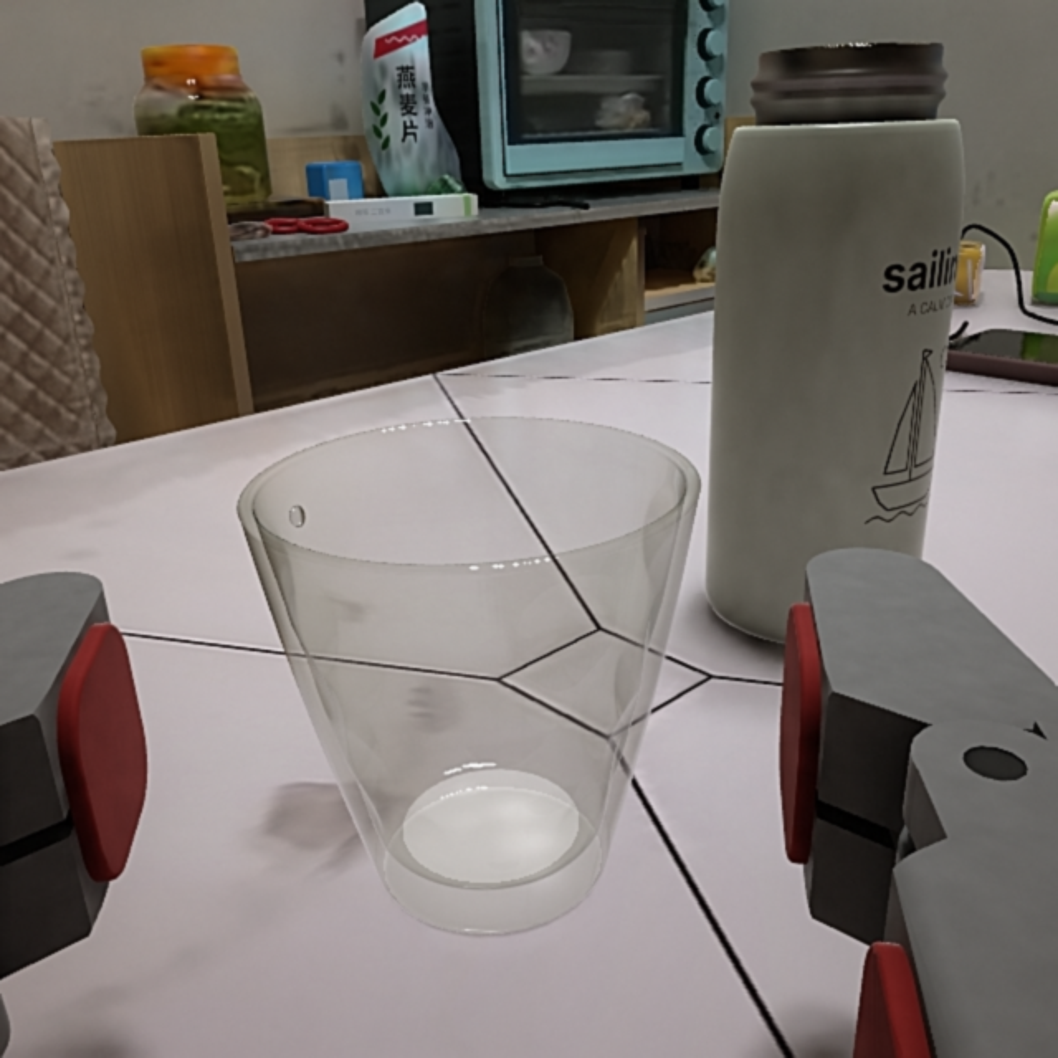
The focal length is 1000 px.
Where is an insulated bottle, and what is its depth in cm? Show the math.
Position in the image: (814, 207)
Endpoints: (712, 333), (946, 348)
Span in the image = √((946 − 712)² + (348 − 333)²) = 234 px
Actual span ≈ 6.3 cm
Distance = focal length × actual span ÷ span in the image = 1000 × 6.3 ÷ 234 = 26.9 cm
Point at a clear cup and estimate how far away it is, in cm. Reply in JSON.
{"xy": [486, 599], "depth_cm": 15.0}
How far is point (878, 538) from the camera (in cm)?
28.3
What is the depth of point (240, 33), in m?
1.319
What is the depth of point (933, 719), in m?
0.111
